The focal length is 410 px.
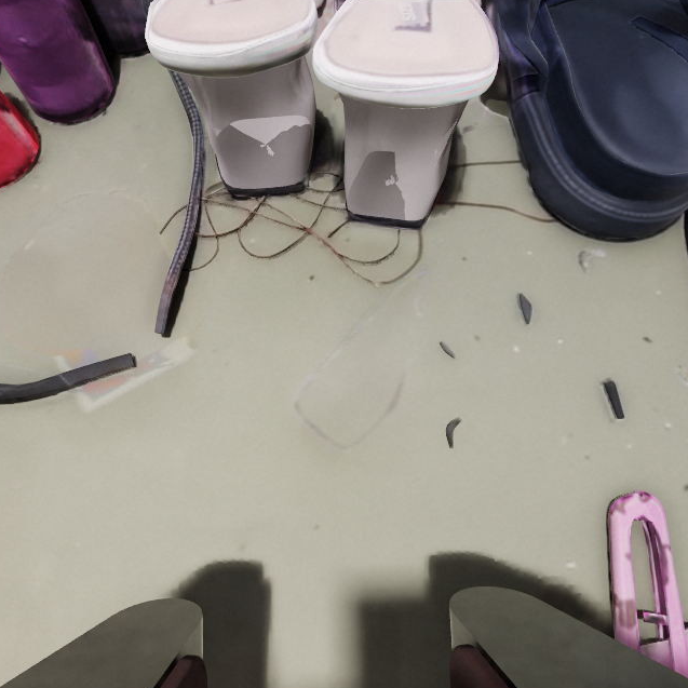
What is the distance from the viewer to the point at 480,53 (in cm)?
13.0

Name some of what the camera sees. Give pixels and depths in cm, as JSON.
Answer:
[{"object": "heeled sandal", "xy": [248, 52], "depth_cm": 12.4}, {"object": "purple thread cone", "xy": [45, 13], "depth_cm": 16.7}, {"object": "pink snips", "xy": [619, 545], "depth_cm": 14.8}]

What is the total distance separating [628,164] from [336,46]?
0.377 ft

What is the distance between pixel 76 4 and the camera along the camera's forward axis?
17.8cm

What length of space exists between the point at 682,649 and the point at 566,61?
0.222 meters

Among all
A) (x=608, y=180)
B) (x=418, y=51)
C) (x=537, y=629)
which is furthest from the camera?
(x=608, y=180)

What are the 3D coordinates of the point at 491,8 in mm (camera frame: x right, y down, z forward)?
(76, -178, 229)

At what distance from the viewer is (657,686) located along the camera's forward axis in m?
0.066

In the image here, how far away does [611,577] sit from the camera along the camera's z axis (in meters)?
0.147

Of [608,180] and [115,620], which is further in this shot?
[608,180]

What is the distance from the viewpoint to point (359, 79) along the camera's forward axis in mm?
121

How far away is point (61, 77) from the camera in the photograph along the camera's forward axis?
18.6 cm

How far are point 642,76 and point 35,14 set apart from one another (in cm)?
25.7

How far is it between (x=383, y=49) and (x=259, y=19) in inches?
1.63

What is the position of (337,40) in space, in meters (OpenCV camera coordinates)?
(-0.003, -0.093, 0.129)

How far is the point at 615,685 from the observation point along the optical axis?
0.066 metres

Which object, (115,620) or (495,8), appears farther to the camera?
(495,8)

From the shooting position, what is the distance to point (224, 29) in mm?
128
